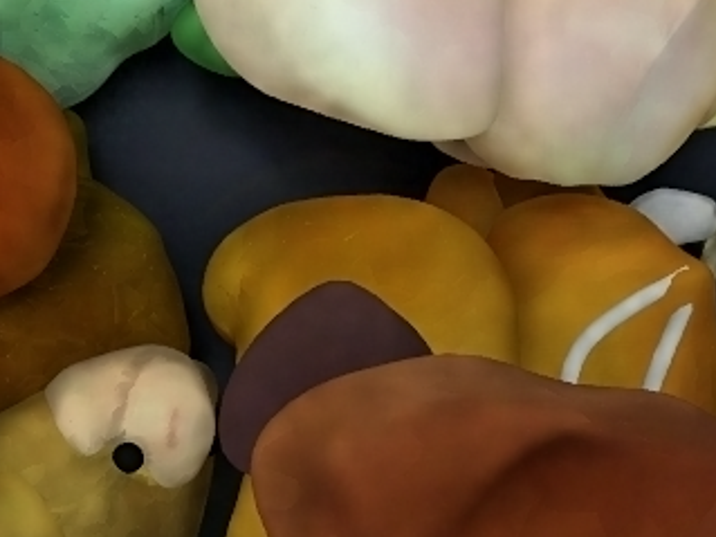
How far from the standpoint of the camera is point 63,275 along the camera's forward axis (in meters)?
0.199

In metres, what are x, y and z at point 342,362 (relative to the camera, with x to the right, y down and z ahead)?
(-0.002, 0.009, 0.152)

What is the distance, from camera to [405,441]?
0.133 meters

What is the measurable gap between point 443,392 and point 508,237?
0.264 feet

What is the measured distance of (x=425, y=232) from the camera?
201 mm

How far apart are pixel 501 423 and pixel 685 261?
8.3 centimetres

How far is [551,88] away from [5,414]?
3.15 inches

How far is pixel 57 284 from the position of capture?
0.198 meters

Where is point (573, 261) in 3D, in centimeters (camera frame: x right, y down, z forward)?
(2.8, -0.1, 20.5)

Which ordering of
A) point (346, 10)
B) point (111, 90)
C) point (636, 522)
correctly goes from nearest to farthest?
point (636, 522) → point (346, 10) → point (111, 90)

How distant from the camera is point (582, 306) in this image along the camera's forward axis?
202 mm

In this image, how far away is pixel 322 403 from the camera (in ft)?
0.460

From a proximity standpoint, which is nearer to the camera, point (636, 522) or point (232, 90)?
point (636, 522)

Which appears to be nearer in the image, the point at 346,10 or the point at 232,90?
the point at 346,10

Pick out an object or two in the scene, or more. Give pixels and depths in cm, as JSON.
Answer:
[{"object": "pink plush duck", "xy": [631, 30], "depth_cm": 19.4}, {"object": "reddish-brown plush toy", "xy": [519, 502], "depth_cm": 13.4}]

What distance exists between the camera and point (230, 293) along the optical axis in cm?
20.7

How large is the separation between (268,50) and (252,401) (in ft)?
0.178

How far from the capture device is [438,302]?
19.5cm
